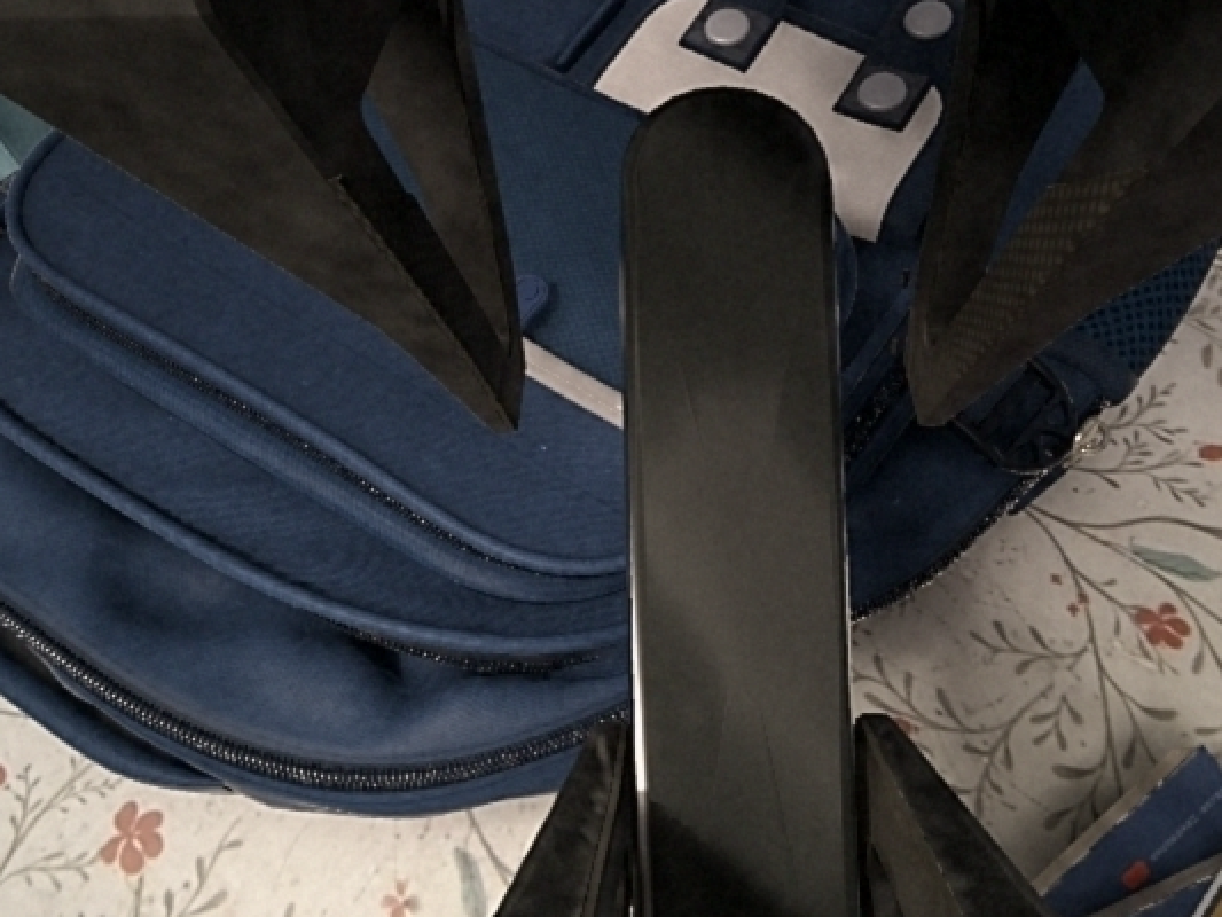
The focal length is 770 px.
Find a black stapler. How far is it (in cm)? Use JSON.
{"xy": [753, 549], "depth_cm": 9.4}
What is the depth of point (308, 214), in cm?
6.7
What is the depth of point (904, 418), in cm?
22.7
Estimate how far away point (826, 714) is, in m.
0.089
